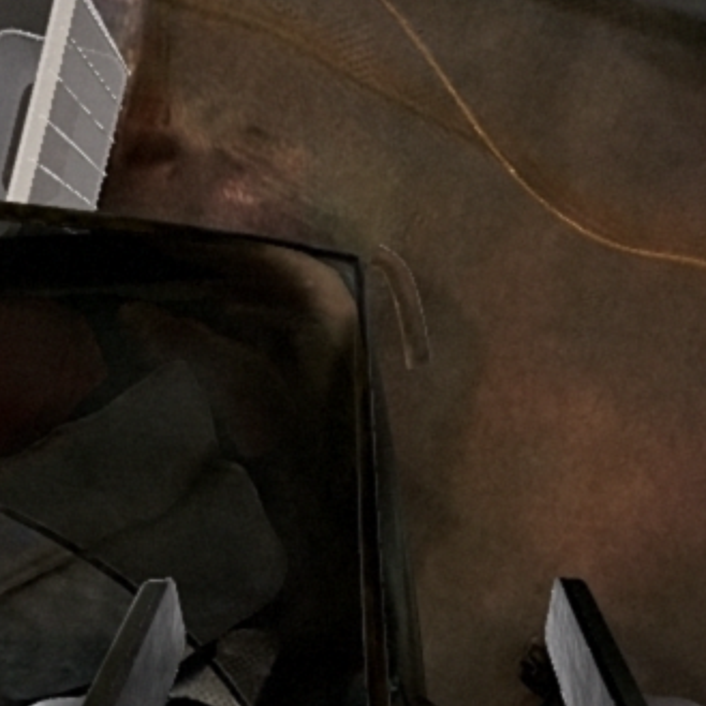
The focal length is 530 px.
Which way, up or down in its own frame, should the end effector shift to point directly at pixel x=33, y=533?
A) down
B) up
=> A
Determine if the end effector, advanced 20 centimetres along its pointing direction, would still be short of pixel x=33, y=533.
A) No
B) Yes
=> A
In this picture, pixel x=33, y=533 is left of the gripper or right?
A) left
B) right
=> A
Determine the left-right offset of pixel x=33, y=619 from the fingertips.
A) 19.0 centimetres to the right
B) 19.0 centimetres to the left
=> B
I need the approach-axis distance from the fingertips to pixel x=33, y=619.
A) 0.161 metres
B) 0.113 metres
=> B
